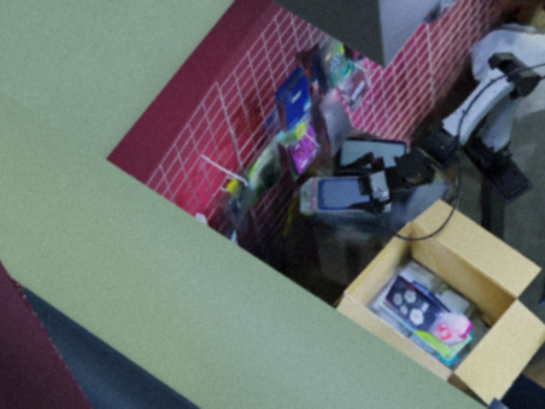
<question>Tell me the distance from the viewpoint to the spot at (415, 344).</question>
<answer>4.16 m</answer>
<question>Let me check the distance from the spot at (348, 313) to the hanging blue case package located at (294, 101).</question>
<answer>0.49 m</answer>
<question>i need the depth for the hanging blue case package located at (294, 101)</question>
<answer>4.25 m</answer>
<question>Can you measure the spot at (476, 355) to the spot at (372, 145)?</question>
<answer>0.74 m</answer>
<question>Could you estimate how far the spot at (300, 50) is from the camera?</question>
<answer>4.36 m</answer>
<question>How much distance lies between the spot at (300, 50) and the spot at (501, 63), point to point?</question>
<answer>0.46 m</answer>
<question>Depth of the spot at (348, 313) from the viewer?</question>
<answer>4.23 m</answer>
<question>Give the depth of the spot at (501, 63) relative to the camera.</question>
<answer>4.30 m</answer>
